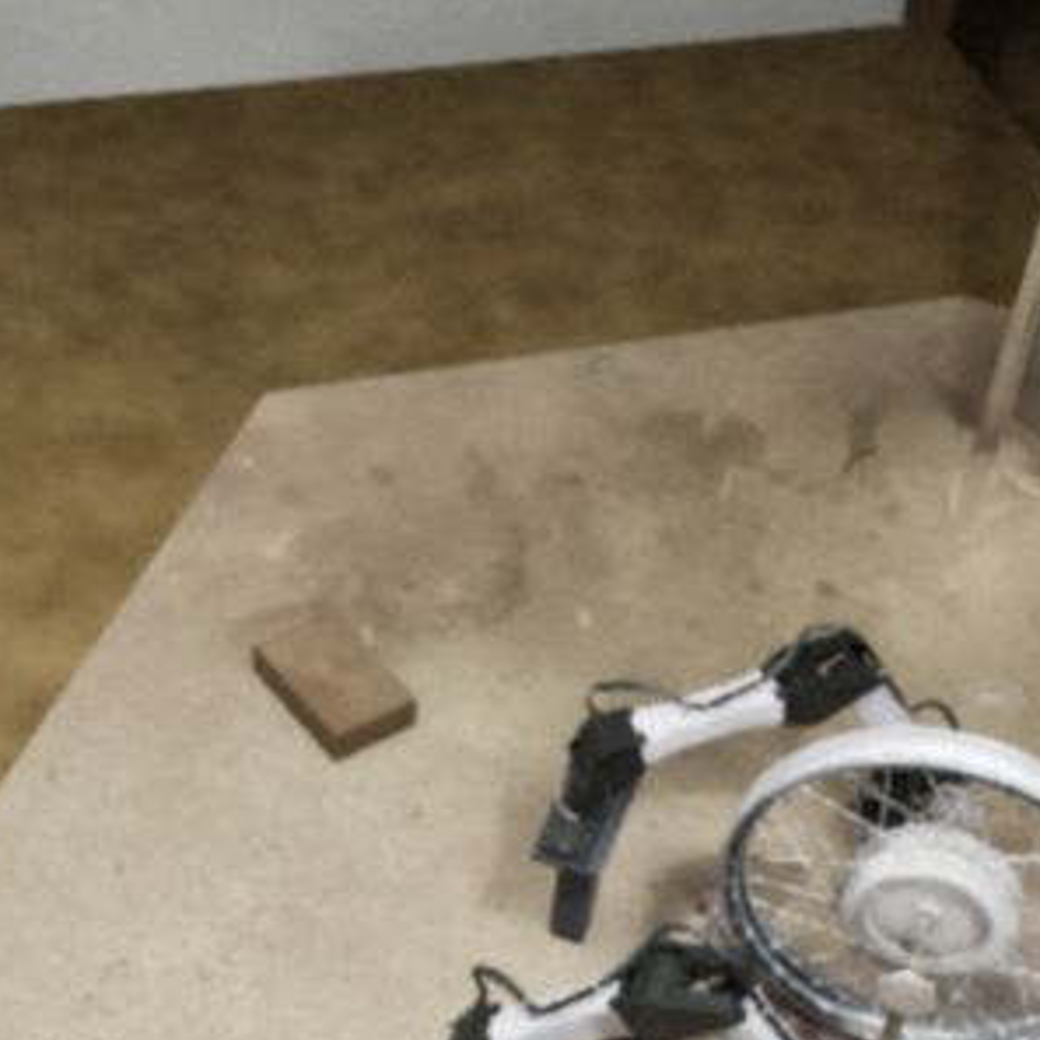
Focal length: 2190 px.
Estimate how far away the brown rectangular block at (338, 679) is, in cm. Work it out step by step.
Physical size: about 15.9 cm
Endpoints: (297, 717), (371, 651)
Size in the image = sqrt((371 - 297)^2 + (717 - 651)^2) = 99 px
Depth = focal length * physical size / size in the image = 2190 * 15.9 / 99 = 351.7 cm
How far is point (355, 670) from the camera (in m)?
3.364
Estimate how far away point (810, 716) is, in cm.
283.7
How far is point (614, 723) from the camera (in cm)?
282.7
